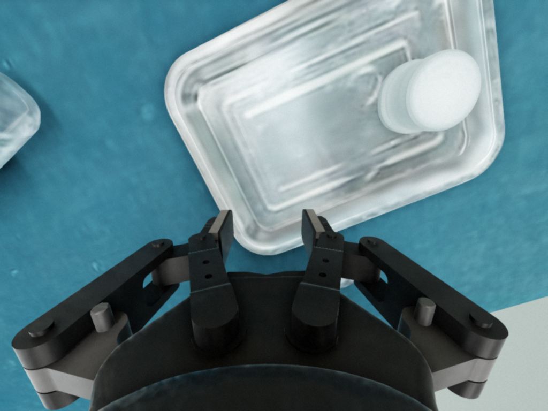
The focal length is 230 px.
Camera-to-small white jar near (x=395, y=120) range?
1. 40 millimeters
2. 191 millimeters
3. 87 millimeters
-> 2
Tell me which of the spot at (x=130, y=380) and the spot at (x=271, y=88) is more distant from the lens.
1. the spot at (x=130, y=380)
2. the spot at (x=271, y=88)
-> 2
Camera distance of the spot at (x=197, y=67)?
1. 181 millimeters
2. 394 millimeters
3. 83 millimeters
-> 1
Roughly how far is the small white jar near (x=395, y=120) from the spot at (x=390, y=183) in the actual scene?
1. 62 millimeters
2. 30 millimeters
3. 43 millimeters
-> 1
i need the depth for the spot at (x=390, y=183)
1. 104 millimeters
2. 496 millimeters
3. 1085 millimeters
4. 227 millimeters
-> 4
please estimate depth for the spot at (x=285, y=123)
1. 438 millimeters
2. 925 millimeters
3. 208 millimeters
-> 3
